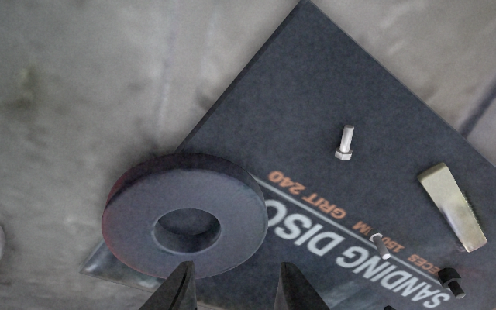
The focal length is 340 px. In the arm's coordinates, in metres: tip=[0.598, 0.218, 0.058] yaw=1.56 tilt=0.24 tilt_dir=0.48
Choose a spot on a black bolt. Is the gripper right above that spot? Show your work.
Black bolt: at (448, 280)
Going straight down, the gripper lands at: (216, 108)
Gap right in the picture ≈ 0.184 m
Gap up in the picture ≈ -0.166 m
Picture right, in the arm's axes = (cos(yaw), sin(yaw)) = (cos(1.56), sin(1.56)) = (0.011, 1.000)
Picture up, in the arm's axes = (-sin(yaw), cos(yaw)) = (-1.000, 0.011)
Move = gap right * picture right + gap up * picture up = 0.184 * (0.011, 1.000) + (-0.166) * (-1.000, 0.011) = (0.168, 0.182) m
Goal = tip + move = (0.598, 0.218) + (0.168, 0.182) = (0.766, 0.400) m
Distance to move = sqrt(0.168^2 + 0.182^2) = 0.248 m
Lined up (within 0.02 m)? 0.248 >= 0.02, so no
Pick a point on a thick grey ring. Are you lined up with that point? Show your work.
Thick grey ring: at (172, 180)
Going straight down, the gripper lands at: (216, 108)
Gap right in the picture ≈ -0.026 m
Gap up in the picture ≈ -0.033 m
Picture right, in the arm's axes = (cos(yaw), sin(yaw)) = (cos(1.56), sin(1.56)) = (0.011, 1.000)
Picture up, in the arm's axes = (-sin(yaw), cos(yaw)) = (-1.000, 0.011)
Move = gap right * picture right + gap up * picture up = -0.026 * (0.011, 1.000) + (-0.033) * (-1.000, 0.011) = (0.033, -0.026) m
Goal = tip + move = (0.598, 0.218) + (0.033, -0.026) = (0.631, 0.192) m
Distance to move = sqrt(0.033^2 + (-0.026)^2) = 0.042 m
Lined up (within 0.02 m)? 0.042 >= 0.02, so no
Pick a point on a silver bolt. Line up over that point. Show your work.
Silver bolt: at (346, 154)
Going straight down, the gripper lands at: (216, 108)
Gap right in the picture ≈ 0.070 m
Gap up in the picture ≈ -0.027 m
Picture right, in the arm's axes = (cos(yaw), sin(yaw)) = (cos(1.56), sin(1.56)) = (0.011, 1.000)
Picture up, in the arm's axes = (-sin(yaw), cos(yaw)) = (-1.000, 0.011)
Move = gap right * picture right + gap up * picture up = 0.070 * (0.011, 1.000) + (-0.027) * (-1.000, 0.011) = (0.028, 0.070) m
Goal = tip + move = (0.598, 0.218) + (0.028, 0.070) = (0.626, 0.288) m
Distance to move = sqrt(0.028^2 + 0.070^2) = 0.075 m
Lined up already (within 0.02 m)? 0.075 >= 0.02, so no
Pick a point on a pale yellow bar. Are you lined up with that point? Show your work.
Pale yellow bar: at (435, 180)
Going straight down, the gripper lands at: (216, 108)
Gap right in the picture ≈ 0.135 m
Gap up in the picture ≈ -0.056 m
Picture right, in the arm's axes = (cos(yaw), sin(yaw)) = (cos(1.56), sin(1.56)) = (0.011, 1.000)
Picture up, in the arm's axes = (-sin(yaw), cos(yaw)) = (-1.000, 0.011)
Move = gap right * picture right + gap up * picture up = 0.135 * (0.011, 1.000) + (-0.056) * (-1.000, 0.011) = (0.057, 0.134) m
Goal = tip + move = (0.598, 0.218) + (0.057, 0.134) = (0.655, 0.352) m
Distance to move = sqrt(0.057^2 + 0.134^2) = 0.146 m
Lined up (within 0.02 m)? 0.146 >= 0.02, so no
